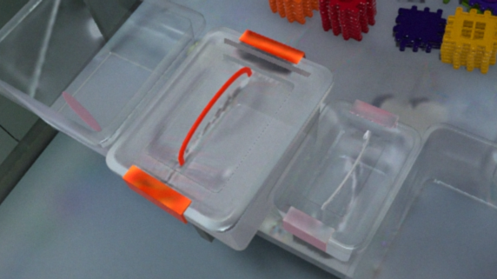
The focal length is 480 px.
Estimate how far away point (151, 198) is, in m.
0.401
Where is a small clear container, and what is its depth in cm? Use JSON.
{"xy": [315, 228], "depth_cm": 38.7}
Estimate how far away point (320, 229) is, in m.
0.386
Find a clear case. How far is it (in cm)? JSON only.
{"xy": [233, 153], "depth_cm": 41.3}
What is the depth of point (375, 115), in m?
0.426
